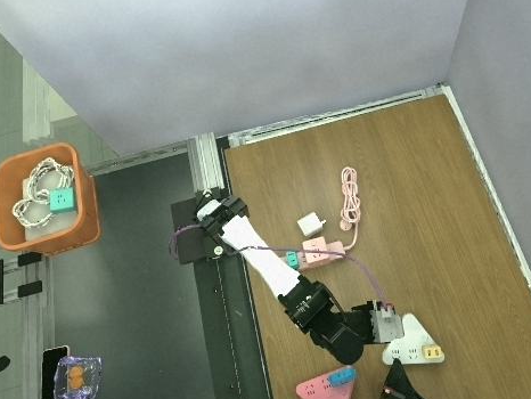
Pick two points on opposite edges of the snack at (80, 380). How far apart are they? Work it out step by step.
Real span ≈ 11.3 cm
Edge pixels: (53, 379), (99, 381)
Span in pixels = √((99 − 53)² + (381 − 379)²) = 46 px
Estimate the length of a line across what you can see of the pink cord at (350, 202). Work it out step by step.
Real span ≈ 18.3 cm
Edge pixels: (350, 228), (351, 167)
Span in pixels = √((351 − 350)² + (228 − 167)²) = 61 px
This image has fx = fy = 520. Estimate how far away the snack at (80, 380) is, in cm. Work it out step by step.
Depth = focal length × real span / span in pixels = 520 × 11.3 / 46 = 127.7 cm
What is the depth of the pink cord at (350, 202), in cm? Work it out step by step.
Depth = focal length × real span / span in pixels = 520 × 18.3 / 61 = 156.0 cm
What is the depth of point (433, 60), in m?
1.551
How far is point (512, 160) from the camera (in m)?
1.318
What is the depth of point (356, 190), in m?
1.482
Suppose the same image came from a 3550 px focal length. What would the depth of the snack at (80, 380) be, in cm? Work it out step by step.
Depth = focal length × real span / span in pixels = 3550 × 11.3 / 46 = 872.1 cm
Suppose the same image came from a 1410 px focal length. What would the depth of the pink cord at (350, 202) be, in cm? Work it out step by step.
Depth = focal length × real span / span in pixels = 1410 × 18.3 / 61 = 423.0 cm
